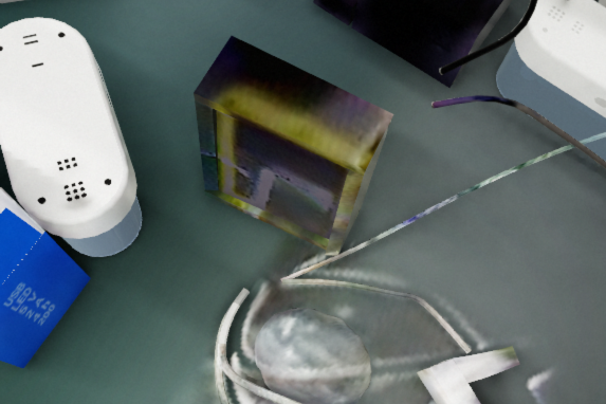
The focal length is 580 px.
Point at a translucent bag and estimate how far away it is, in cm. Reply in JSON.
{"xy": [315, 346], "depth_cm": 48.6}
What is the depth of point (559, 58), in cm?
50.8
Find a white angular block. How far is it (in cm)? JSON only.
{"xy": [446, 385], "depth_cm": 45.8}
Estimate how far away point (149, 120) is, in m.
0.537
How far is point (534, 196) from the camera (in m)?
0.565
